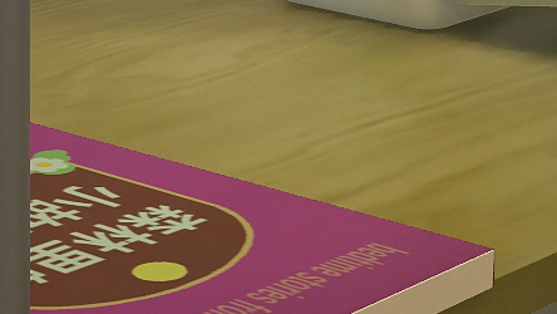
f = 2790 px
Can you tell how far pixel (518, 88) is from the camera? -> Somewhere near 111.6 cm.
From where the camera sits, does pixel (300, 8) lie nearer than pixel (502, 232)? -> Nope
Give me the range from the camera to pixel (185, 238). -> 88.6 cm or so.
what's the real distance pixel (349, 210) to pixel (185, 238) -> It's about 6.3 cm.
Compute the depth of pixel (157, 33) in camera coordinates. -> Its depth is about 118.5 cm.
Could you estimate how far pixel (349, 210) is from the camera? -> The camera is 91.9 cm from pixel (349, 210).
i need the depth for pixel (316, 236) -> 89.2 cm, roughly.
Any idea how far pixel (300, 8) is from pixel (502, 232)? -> Somewhere around 31.2 cm.
